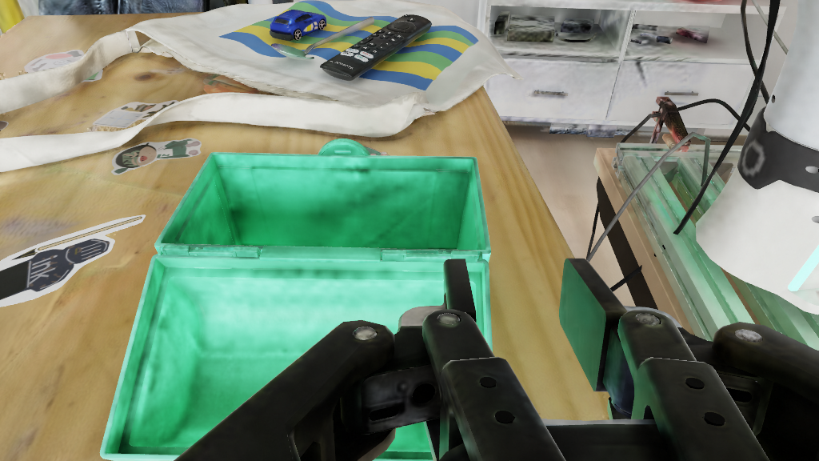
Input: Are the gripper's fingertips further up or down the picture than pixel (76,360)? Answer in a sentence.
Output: In the picture, the gripper's fingertips appear further up.
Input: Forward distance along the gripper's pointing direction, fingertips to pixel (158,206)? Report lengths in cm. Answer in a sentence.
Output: The forward offset of pixel (158,206) from the gripper's fingertips along the gripper's axis is 17.7 centimeters.
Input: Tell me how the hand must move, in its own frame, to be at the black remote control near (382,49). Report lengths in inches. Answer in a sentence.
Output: Measured from the fingertips in the gripper's frame, the black remote control near (382,49) lies 2.5 inches to the left, 2.5 inches up and 15.5 inches forward.
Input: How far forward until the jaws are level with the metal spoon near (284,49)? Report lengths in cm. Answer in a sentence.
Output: In the gripper's forward direction, the gap from the tips to the metal spoon near (284,49) measures 39.5 centimeters.
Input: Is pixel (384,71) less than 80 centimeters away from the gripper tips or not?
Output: Yes
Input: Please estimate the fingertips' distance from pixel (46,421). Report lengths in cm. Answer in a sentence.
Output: Measured at the fingertips, my distance to pixel (46,421) is 20.2 centimeters.
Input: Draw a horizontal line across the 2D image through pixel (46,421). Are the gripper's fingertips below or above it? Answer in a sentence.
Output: In the 2D image, the gripper's fingertips are above pixel (46,421).
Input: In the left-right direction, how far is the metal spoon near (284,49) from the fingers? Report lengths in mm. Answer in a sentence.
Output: The left/right displacement of the metal spoon near (284,49) relative to the tool tip is 159 millimeters to the left.
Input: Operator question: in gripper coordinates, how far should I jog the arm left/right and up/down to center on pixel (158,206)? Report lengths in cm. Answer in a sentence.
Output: The in-plane displacement from the gripper axis to pixel (158,206) amounts to 19.5 centimeters to the left and 2.8 centimeters down.
